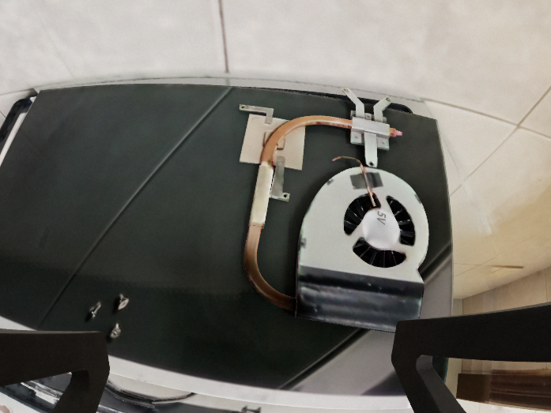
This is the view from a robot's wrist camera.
Check whether the distance from the camera to the cooling fan seen at x=334, y=280 is below 7cm. No.
Check whether the distance from the camera to the spot at x=301, y=126 is below 30cm. Yes.
Check whether the distance from the camera to the spot at x=257, y=211 is below 10cm. No.
Check whether the distance from the camera to the spot at x=351, y=191 is below 13cm. No.
Check whether the distance from the camera to the spot at x=234, y=371 is below 26cm. Yes.
Check whether the distance from the camera to the spot at x=344, y=152 is below 27cm. Yes.
Which lies at a shorter distance from the camera: the spot at x=164, y=347 or the spot at x=84, y=95? The spot at x=164, y=347.
